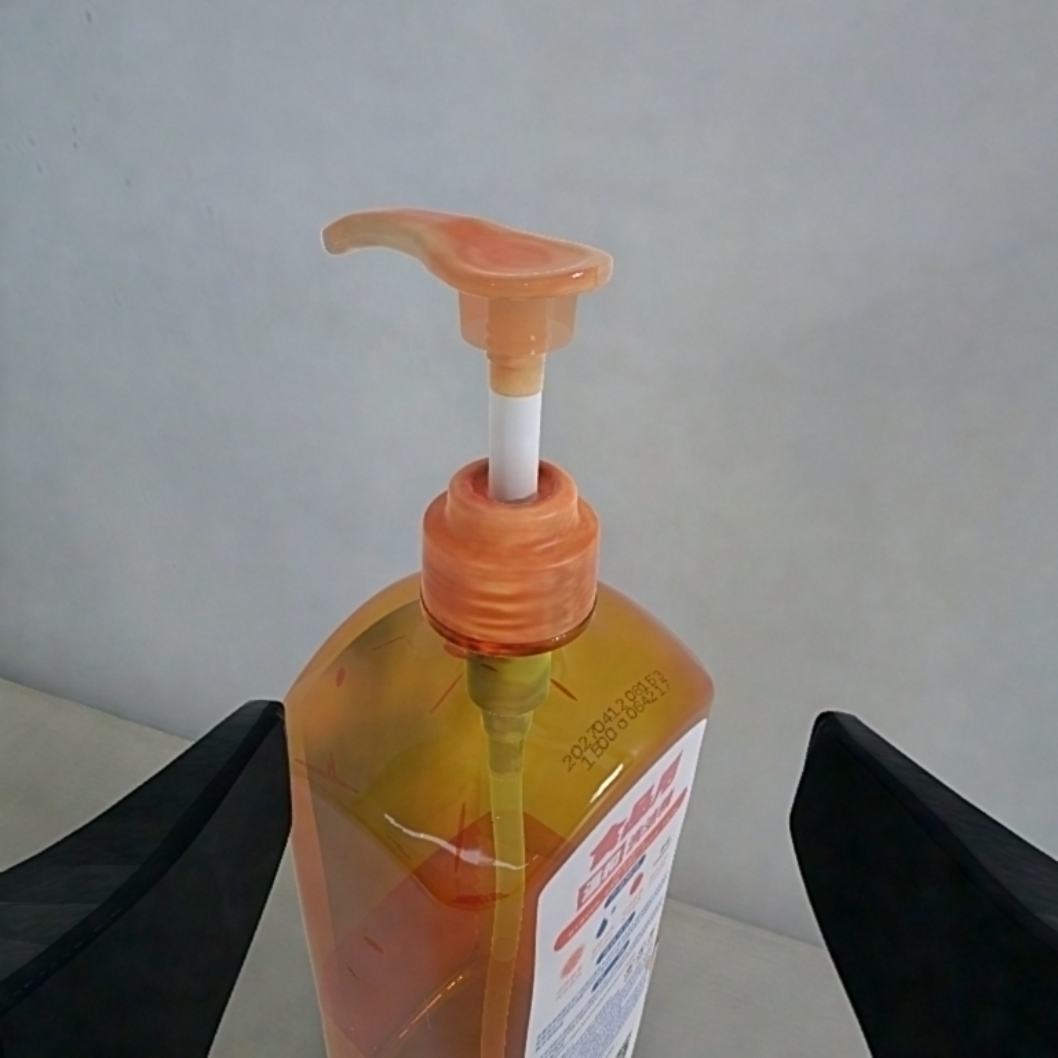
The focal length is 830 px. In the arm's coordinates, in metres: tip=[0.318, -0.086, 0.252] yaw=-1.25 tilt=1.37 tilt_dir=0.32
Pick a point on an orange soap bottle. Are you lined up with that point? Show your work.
Orange soap bottle: pixel (520, 847)
Where the gripper would land, going straight down: below the image
Offset right in the image ≈ -0.003 m
Offset up in the image ≈ 0.009 m
Image right, in the arm's axes = (cos(yaw), sin(yaw)) = (cos(-1.25), sin(-1.25)) = (0.315, -0.949)
Image up, in the arm's axes = (-sin(yaw), cos(yaw)) = (0.949, 0.315)
Move = offset right · image right + offset up · image up = -0.003 · (0.315, -0.949) + 0.009 · (0.949, 0.315) = (0.008, 0.006) m
Target = tip + move = (0.318, -0.086) + (0.008, 0.006) = (0.326, -0.080) m
Length of the move = √(0.008² + 0.006²) = 0.010 m
Lined up (within 0.02 m)? 0.010 < 0.02, so yes
